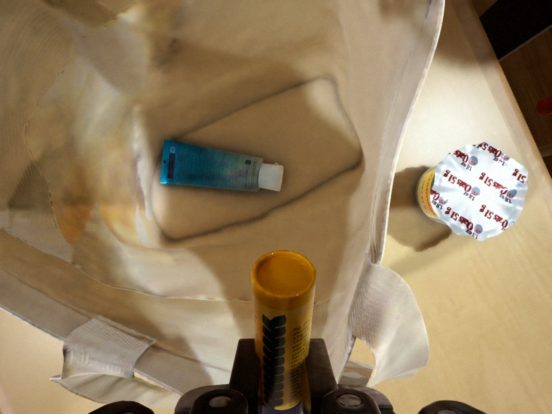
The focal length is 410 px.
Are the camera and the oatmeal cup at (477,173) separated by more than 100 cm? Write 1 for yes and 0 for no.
0
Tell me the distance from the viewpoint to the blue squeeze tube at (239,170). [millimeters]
About 478 mm.
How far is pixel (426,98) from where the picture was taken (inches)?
About 19.9 in.
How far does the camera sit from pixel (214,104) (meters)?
About 0.496 m.
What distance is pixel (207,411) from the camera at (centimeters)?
About 8.1 cm.
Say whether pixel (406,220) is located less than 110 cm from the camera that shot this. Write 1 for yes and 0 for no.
1
